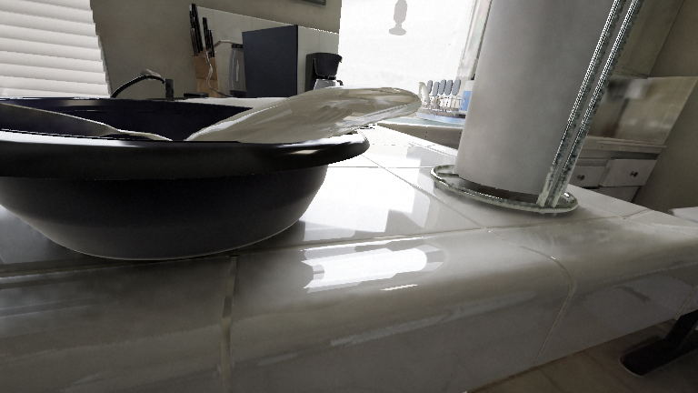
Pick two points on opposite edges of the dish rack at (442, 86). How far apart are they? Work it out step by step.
Actual size ≈ 19.1 cm
Edge pixels: (440, 121), (447, 81)
Apparent size = √((447 - 440)² + (121 - 81)²) = 41 px
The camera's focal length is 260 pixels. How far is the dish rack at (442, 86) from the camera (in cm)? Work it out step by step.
Distance = focal length · actual size / apparent size = 260 · 19.1 / 41 = 121.1 cm
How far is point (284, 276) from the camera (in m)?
0.106
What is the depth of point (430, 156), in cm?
40.1
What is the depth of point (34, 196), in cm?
8.2
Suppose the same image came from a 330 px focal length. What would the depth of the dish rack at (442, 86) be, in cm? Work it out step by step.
Distance = focal length · actual size / apparent size = 330 · 19.1 / 41 = 153.7 cm
